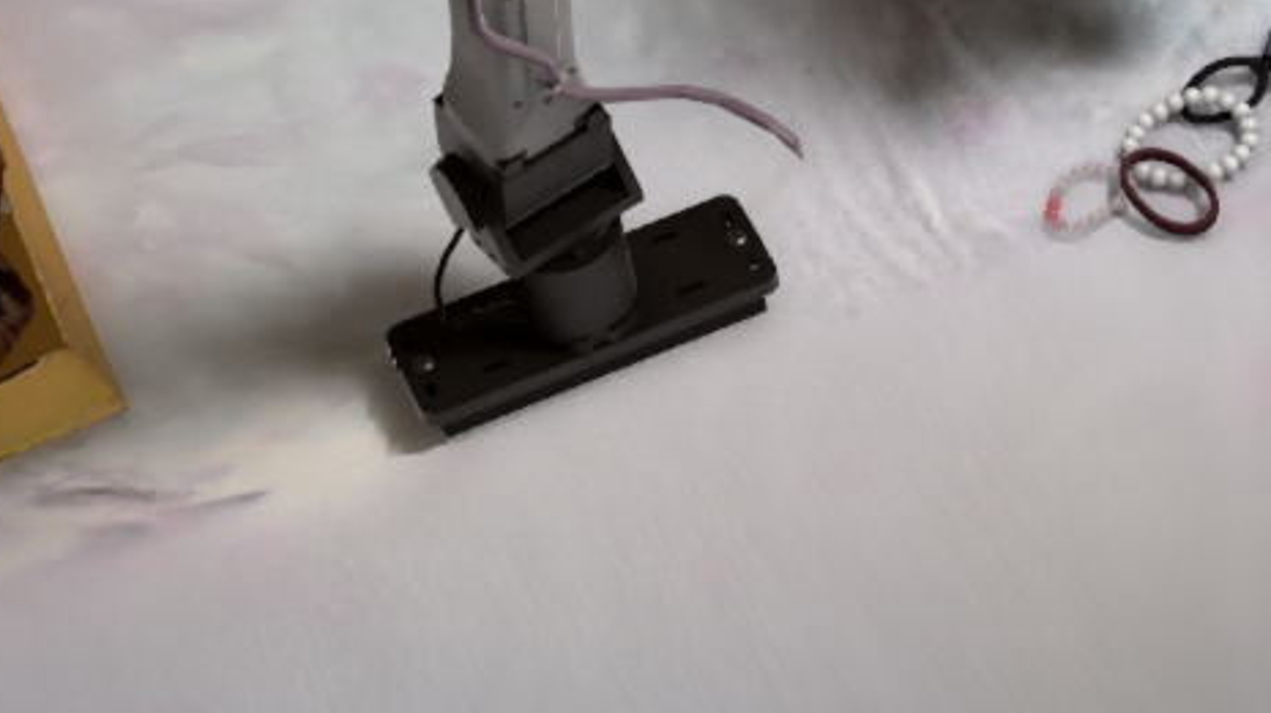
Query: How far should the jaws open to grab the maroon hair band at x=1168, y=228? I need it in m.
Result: 0.04m.
